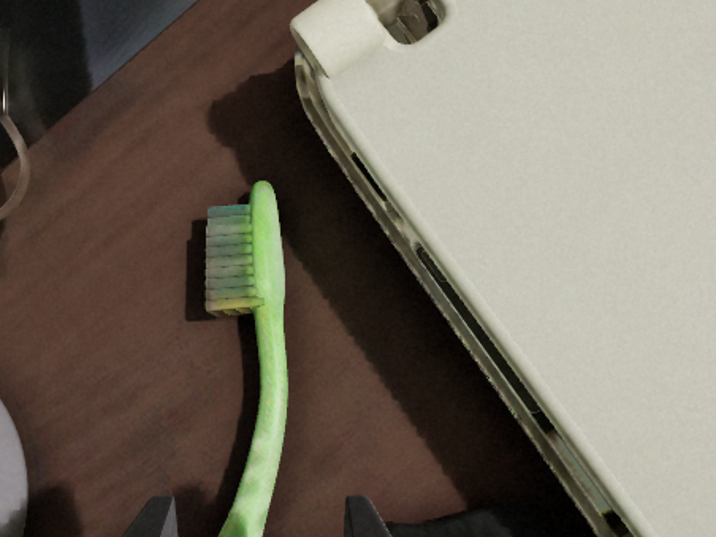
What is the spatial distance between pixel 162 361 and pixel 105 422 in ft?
0.062

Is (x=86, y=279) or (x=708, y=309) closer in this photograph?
(x=708, y=309)

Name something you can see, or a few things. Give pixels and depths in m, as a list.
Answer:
- green toothbrush [233, 279]: 0.167 m

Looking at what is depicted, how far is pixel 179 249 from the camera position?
0.182m

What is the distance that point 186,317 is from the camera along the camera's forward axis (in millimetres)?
180

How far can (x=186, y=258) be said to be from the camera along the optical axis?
18.2 cm

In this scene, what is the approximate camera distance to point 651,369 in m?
0.132

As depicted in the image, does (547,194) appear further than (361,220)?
No

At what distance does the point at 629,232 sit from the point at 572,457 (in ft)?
0.155

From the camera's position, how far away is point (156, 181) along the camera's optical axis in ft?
0.607

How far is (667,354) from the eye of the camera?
0.132 metres

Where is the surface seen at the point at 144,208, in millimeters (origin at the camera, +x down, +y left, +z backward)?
(-14, 51, -184)

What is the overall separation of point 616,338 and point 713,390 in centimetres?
1.6

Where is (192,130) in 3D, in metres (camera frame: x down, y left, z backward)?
(-0.033, 0.039, -0.186)

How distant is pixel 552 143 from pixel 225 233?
0.231 feet

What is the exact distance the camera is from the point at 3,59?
0.525 feet

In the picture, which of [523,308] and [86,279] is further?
[86,279]

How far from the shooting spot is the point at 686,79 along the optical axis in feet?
0.450
